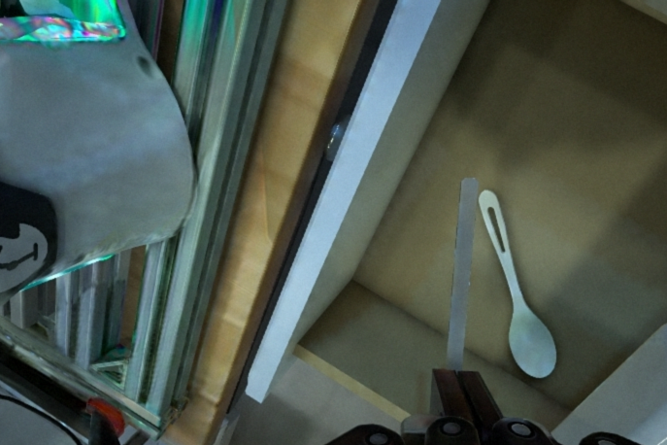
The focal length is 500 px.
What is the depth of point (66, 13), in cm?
26.5
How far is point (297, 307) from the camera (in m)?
0.297
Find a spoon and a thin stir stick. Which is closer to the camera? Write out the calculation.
Spoon: pixel (525, 340), depth ≈ 39.3 cm
Thin stir stick: pixel (463, 261), depth ≈ 15.5 cm
Comparison: 15.5 < 39.3
Closer to the camera: thin stir stick
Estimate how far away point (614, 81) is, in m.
0.297
